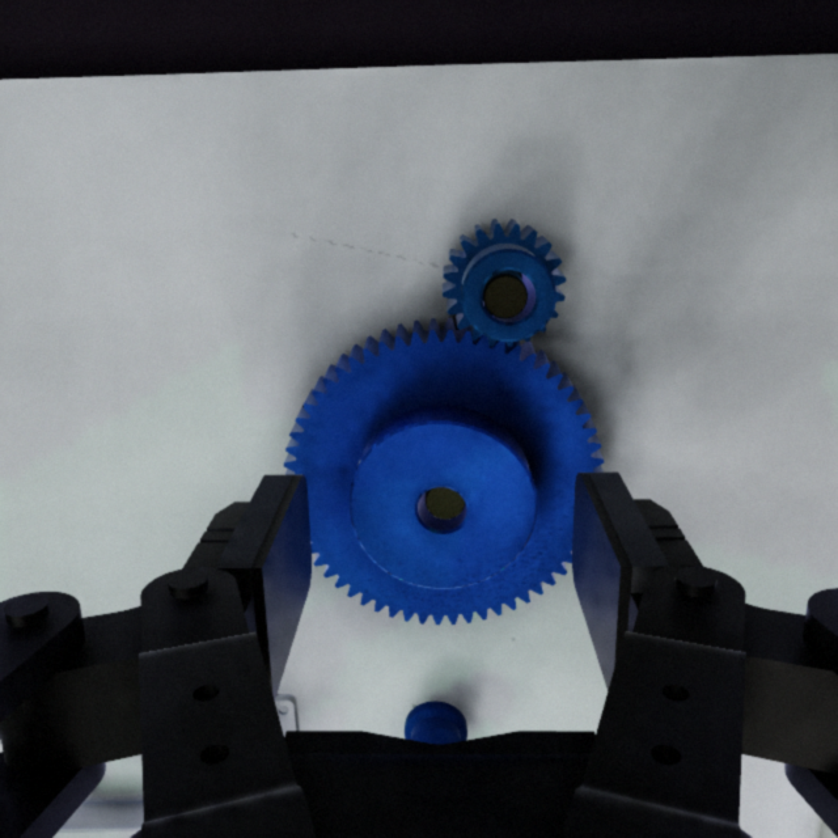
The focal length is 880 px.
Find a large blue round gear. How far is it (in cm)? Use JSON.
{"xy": [379, 407], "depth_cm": 16.4}
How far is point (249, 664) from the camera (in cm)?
8.8
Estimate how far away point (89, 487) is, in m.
0.182
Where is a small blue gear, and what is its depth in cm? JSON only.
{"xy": [466, 287], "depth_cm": 14.7}
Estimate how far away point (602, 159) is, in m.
0.159
